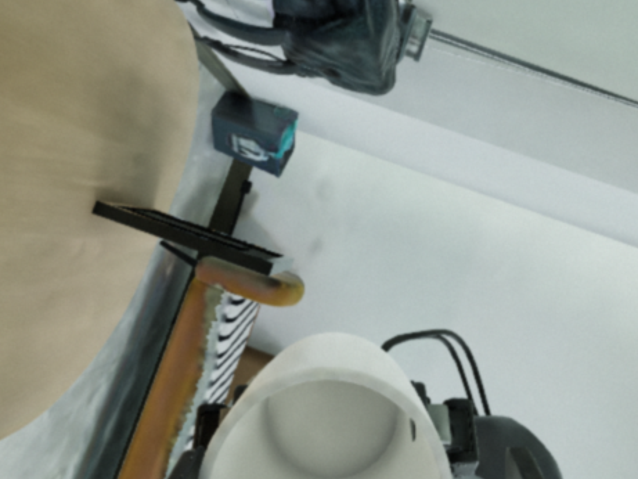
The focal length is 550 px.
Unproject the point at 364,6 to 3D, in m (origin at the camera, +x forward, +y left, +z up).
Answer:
(0.911, -0.082, 0.405)

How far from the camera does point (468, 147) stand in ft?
5.435

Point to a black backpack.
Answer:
(330, 8)

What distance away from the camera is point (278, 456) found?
0.245m

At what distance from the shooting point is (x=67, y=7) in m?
0.444

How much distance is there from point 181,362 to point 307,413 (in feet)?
6.018

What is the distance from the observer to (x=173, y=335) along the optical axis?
199.9 centimetres

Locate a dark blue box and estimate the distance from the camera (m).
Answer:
[259, 129], 2.034 m

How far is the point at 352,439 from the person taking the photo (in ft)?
0.804

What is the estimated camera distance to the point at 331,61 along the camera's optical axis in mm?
1093

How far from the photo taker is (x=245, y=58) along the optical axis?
123.3 centimetres

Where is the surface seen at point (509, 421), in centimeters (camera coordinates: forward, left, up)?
(44.6, -15.5, -14.3)

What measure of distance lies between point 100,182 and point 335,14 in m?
0.563

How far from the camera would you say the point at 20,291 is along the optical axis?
1.775ft

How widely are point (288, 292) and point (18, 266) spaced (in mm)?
1500

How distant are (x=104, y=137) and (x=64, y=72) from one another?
0.107m
